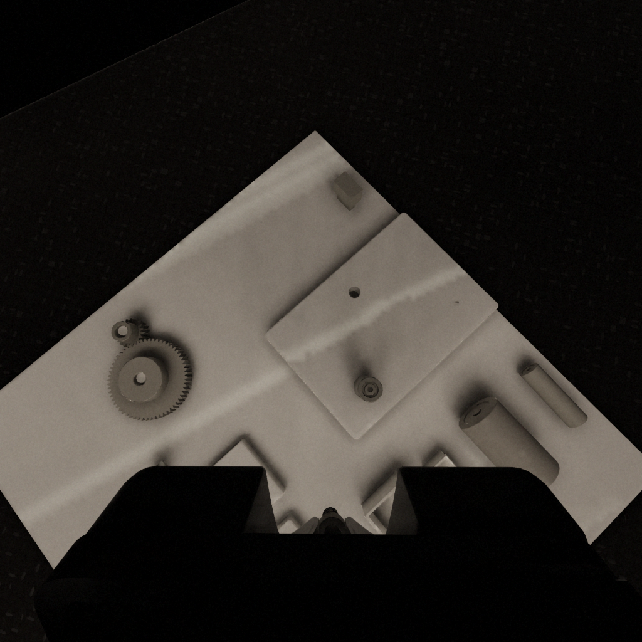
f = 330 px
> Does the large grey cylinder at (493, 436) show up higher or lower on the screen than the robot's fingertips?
higher
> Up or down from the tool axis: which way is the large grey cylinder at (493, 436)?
down
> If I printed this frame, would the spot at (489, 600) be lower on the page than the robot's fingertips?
yes
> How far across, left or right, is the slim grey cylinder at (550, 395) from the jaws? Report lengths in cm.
16.1 centimetres to the right
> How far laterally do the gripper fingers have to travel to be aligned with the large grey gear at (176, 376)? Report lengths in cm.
11.9 centimetres to the left
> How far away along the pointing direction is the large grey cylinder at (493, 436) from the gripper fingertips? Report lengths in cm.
8.0 centimetres
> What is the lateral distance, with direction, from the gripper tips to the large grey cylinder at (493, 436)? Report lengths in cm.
10.9 centimetres to the right
